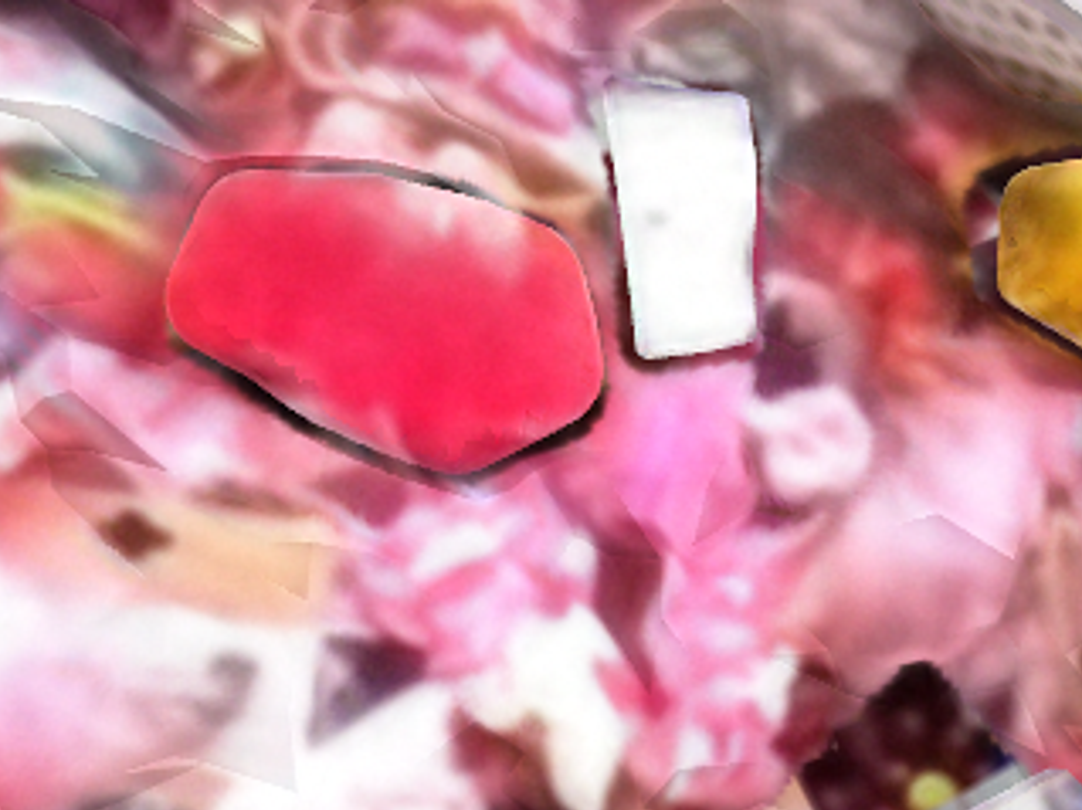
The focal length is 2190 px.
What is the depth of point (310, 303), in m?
0.462
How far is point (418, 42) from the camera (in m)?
0.527
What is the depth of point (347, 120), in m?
0.491
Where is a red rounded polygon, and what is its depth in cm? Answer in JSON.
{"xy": [256, 289], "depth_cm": 46.0}
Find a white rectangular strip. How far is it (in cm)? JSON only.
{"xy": [686, 144], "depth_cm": 53.9}
